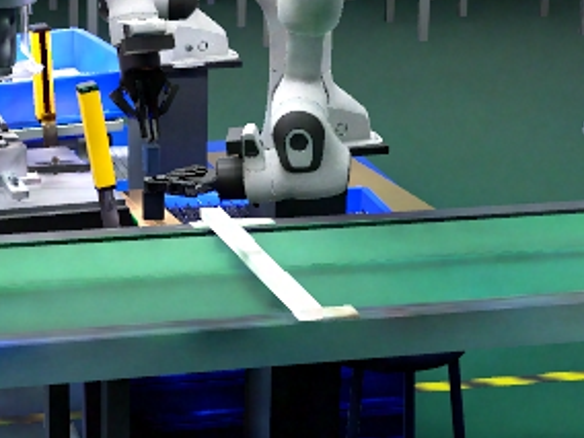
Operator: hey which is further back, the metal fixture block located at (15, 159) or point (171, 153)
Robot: Point (171, 153)
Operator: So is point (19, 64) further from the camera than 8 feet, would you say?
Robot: Yes
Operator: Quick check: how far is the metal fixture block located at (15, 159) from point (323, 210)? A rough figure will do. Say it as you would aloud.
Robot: Two feet
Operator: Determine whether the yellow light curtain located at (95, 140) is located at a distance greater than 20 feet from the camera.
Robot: No
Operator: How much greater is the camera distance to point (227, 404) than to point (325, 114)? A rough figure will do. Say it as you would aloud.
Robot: Two feet
